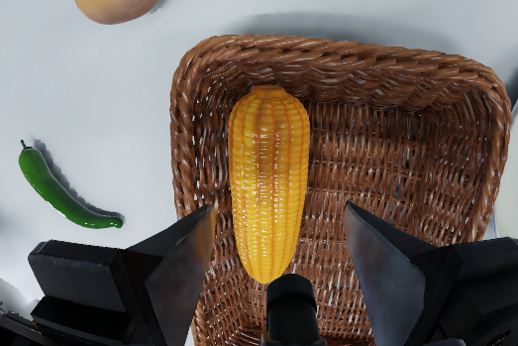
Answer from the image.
<question>the orange yellow corn at pixel (281, 126) how wide
Give it in mm.</question>
<answer>About 45 millimetres.</answer>
<question>Where along the depth axis is the green vegetable at pixel (53, 194), counting from the camera in mm?</question>
<answer>About 259 millimetres.</answer>
<question>How far does the green vegetable at pixel (53, 194) sit from the orange yellow corn at pixel (281, 126) in mm?</question>
<answer>About 267 millimetres.</answer>
